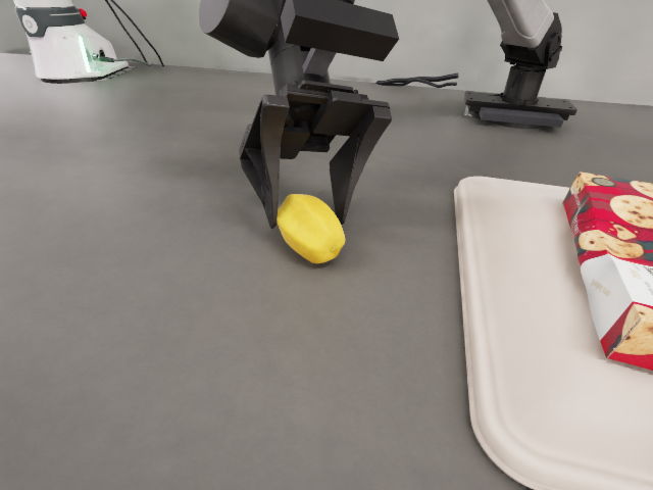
> Estimate the distance from the camera to the yellow fruit at pixel (301, 234).
1) 65 cm
2) 33 cm
2) 33 cm
> Is pixel (37, 431) farther from the camera than pixel (418, 176), or is it the other way around?
1) pixel (418, 176)
2) pixel (37, 431)
1) pixel (418, 176)
> Work out how far pixel (424, 150) is from the camera's viewpoint.
1) 59 cm
2) 90 cm
1) 59 cm
> camera to pixel (46, 100) distance pls
1) 127 cm
2) 367 cm
3) 216 cm
4) 75 cm
4) 75 cm
> Say how far the yellow fruit at pixel (301, 234) is from pixel (353, 478).
1) 19 cm
2) 10 cm
1) 19 cm
> I need to know: is pixel (353, 478) over 44 cm from the camera?
1) No
2) Yes
1) No
> Camera-to-pixel (533, 325) range?
1) 27 cm
2) 14 cm
1) 27 cm
